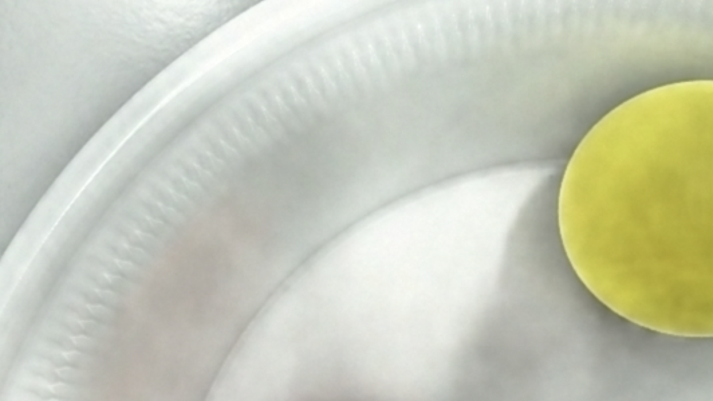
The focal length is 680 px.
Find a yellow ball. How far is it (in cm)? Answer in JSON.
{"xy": [702, 192], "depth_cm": 8.9}
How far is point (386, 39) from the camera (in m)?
0.108
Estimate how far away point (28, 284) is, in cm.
10.3
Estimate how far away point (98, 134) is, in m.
0.107
